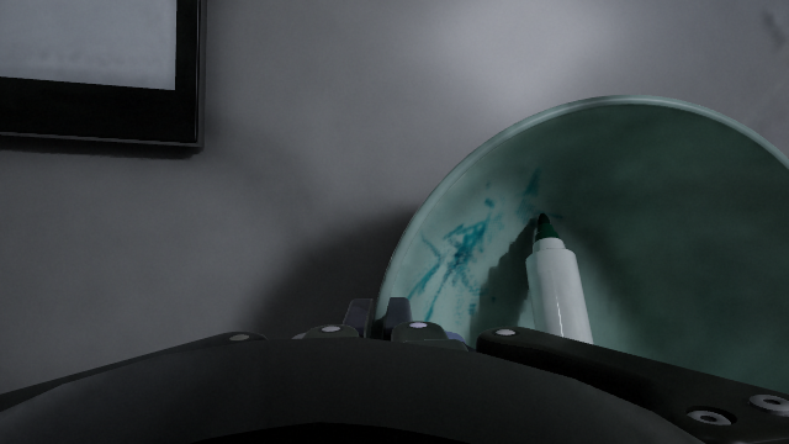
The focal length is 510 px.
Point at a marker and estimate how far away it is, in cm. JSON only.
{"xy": [546, 280], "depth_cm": 18.1}
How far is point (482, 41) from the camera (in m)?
0.236
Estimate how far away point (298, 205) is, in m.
0.223
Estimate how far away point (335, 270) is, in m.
0.228
